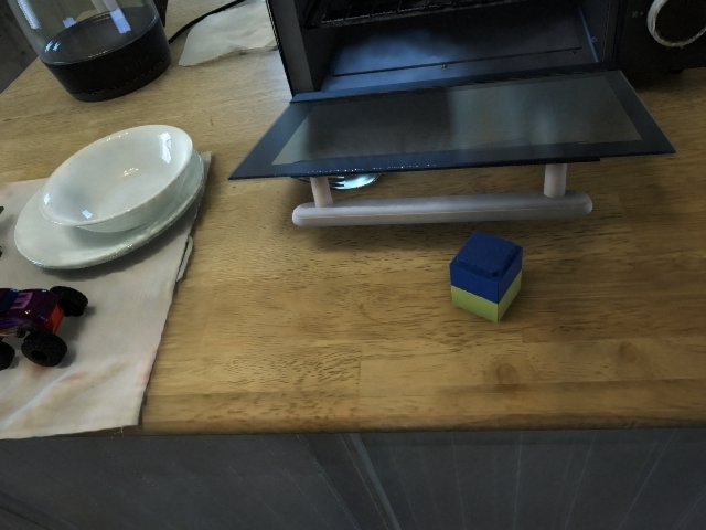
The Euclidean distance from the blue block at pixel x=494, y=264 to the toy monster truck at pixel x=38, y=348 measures 30 cm.
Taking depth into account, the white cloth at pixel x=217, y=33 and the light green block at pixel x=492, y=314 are 57 cm apart.
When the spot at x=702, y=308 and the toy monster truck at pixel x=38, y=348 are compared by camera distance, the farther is the toy monster truck at pixel x=38, y=348.
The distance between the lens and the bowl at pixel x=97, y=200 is 48 cm.
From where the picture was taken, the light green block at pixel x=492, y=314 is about 32 cm away.
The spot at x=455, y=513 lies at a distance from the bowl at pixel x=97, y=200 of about 46 cm.
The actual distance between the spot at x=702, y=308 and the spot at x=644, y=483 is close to 21 cm.
